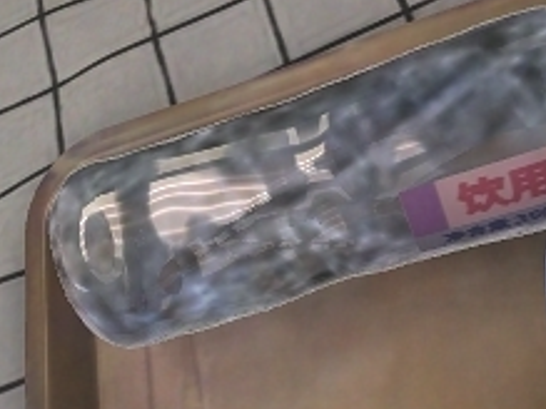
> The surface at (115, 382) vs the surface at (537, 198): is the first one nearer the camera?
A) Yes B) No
B
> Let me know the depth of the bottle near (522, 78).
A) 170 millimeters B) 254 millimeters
A
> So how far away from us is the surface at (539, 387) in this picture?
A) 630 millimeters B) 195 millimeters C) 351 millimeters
B
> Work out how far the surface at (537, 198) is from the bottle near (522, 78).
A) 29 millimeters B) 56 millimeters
A
